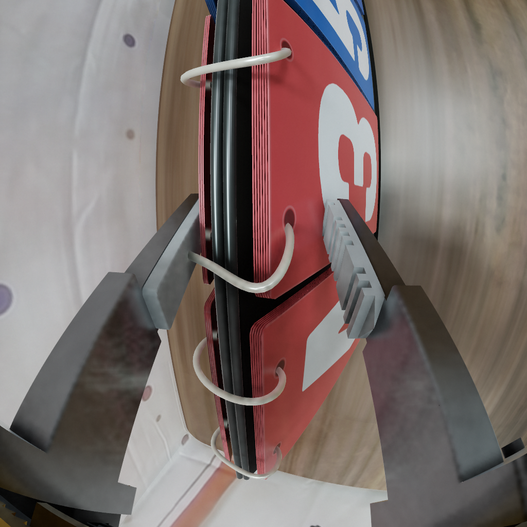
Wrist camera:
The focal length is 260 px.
To be in line with pixel (392, 189), the fingertips should slide 3.5 inches to the right.
Pixel (340, 79) lies to the gripper's right.
Measured along the approach axis, the fingertips are short of pixel (340, 79) by 1.5 inches.
